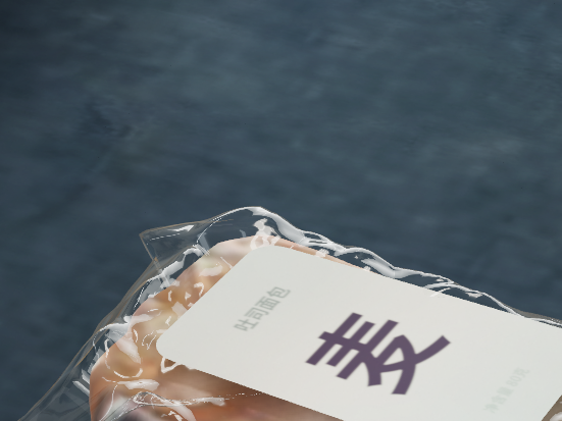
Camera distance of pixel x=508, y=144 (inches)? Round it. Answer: approximately 28 in
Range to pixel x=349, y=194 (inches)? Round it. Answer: approximately 27 in
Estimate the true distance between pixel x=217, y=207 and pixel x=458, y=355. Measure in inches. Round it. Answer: approximately 5 in
